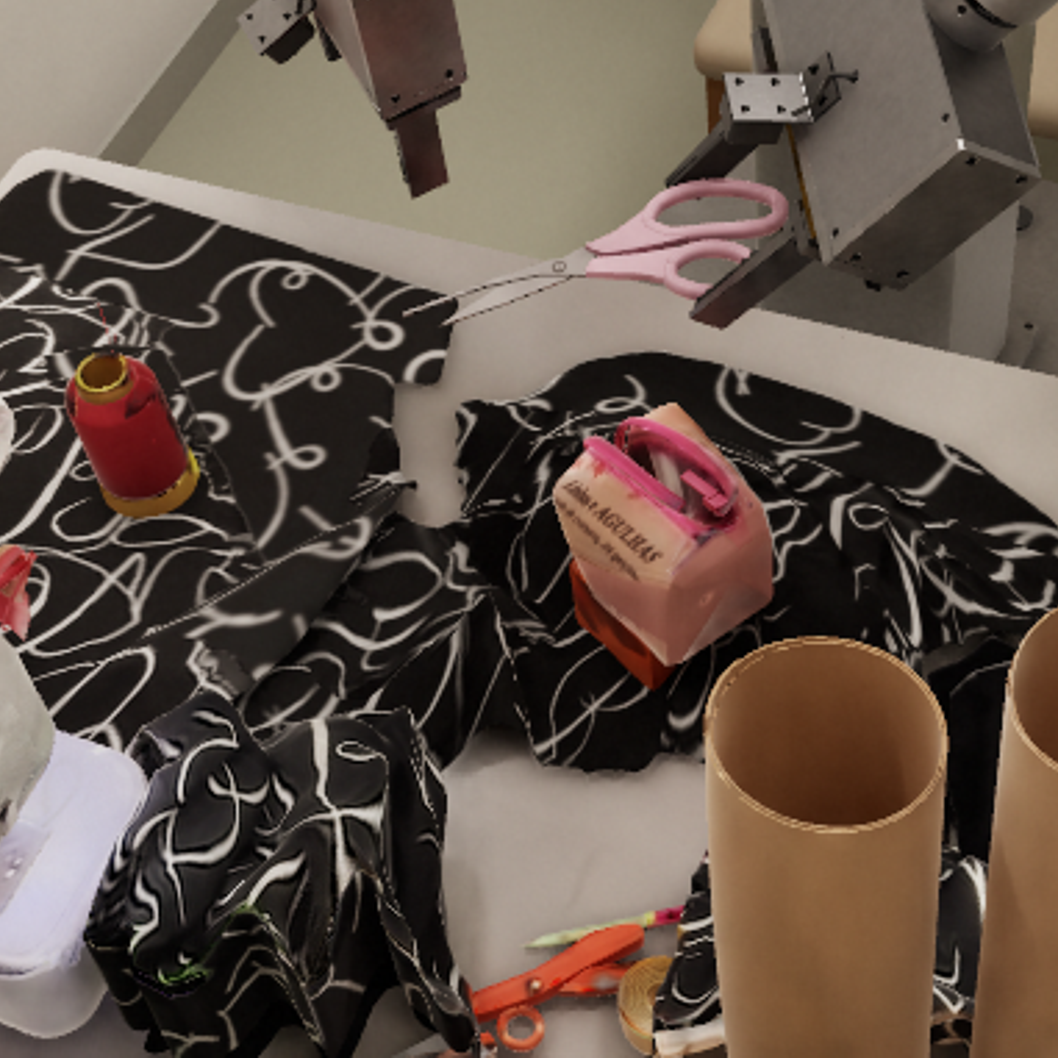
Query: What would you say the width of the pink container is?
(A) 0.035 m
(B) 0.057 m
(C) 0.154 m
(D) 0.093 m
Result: (D) 0.093 m
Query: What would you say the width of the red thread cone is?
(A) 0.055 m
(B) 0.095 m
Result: (A) 0.055 m
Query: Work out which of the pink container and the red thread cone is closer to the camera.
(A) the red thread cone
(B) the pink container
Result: (B) the pink container
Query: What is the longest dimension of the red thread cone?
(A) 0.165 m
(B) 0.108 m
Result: (B) 0.108 m
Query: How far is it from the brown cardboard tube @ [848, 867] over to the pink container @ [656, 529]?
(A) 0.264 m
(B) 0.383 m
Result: (B) 0.383 m
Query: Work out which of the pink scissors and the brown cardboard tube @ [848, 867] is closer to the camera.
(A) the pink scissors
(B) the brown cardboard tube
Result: (B) the brown cardboard tube
